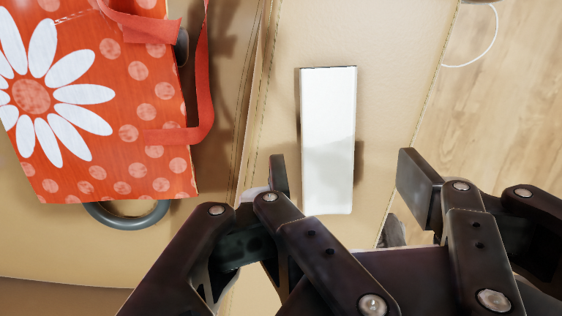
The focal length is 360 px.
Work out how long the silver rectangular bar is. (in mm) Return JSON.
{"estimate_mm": 89}
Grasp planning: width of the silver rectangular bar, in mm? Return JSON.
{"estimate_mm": 31}
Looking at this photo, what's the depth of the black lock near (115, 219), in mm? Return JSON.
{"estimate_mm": 484}
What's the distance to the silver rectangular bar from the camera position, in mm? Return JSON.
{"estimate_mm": 204}
